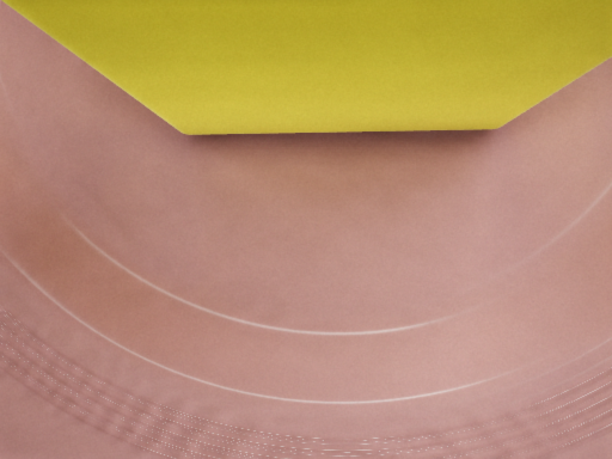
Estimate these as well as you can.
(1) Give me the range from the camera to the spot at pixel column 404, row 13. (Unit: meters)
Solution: 0.042
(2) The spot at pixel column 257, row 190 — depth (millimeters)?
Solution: 93
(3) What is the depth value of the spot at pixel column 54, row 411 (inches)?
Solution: 3.1
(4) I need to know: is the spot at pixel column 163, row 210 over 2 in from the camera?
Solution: Yes.
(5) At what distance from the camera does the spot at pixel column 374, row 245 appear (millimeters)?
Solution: 91
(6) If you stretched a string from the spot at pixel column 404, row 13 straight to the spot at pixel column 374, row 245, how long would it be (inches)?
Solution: 2.1
